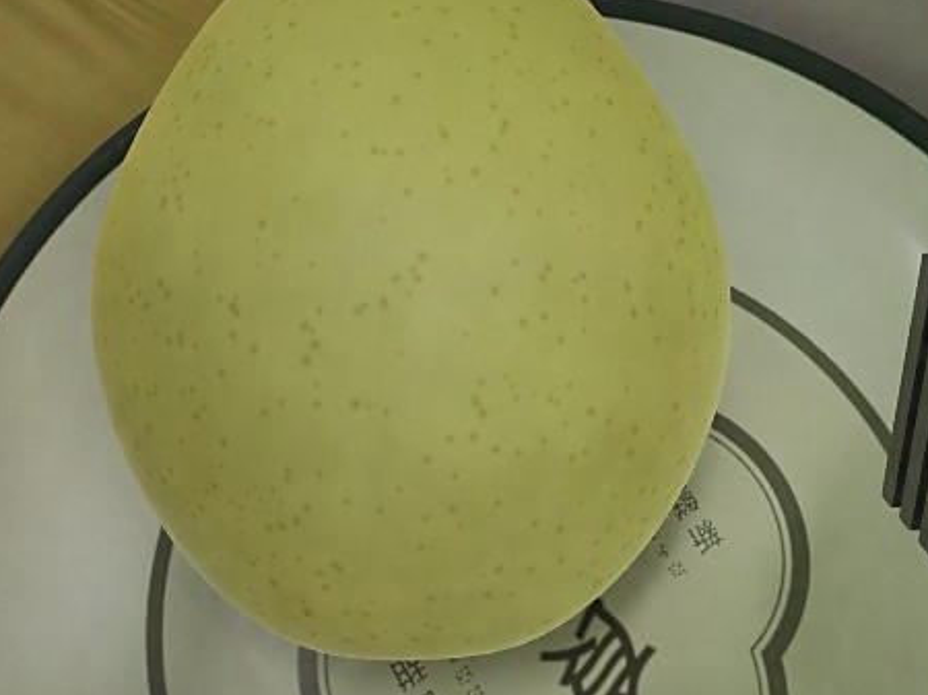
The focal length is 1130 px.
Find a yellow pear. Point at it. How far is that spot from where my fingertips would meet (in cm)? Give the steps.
Where the fingertips would meet: at (435, 333), depth ≈ 10.4 cm
Yellow pear: at (380, 137), depth ≈ 10.2 cm
Ahead = object depth - fingertip depth = 10.2 - 10.4 = -0.2 cm
Right of the fingertips ≈ -0.5 cm
Down from the fingertips ≈ -1.8 cm
Distance = sqrt(ahead^2 + right^2 + down^2) = sqrt((-0.2)^2 + (-0.5)^2 + (-1.8)^2) = 1.9 cm
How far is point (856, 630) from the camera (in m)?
0.165
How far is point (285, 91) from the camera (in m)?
0.106
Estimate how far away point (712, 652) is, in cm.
16.3
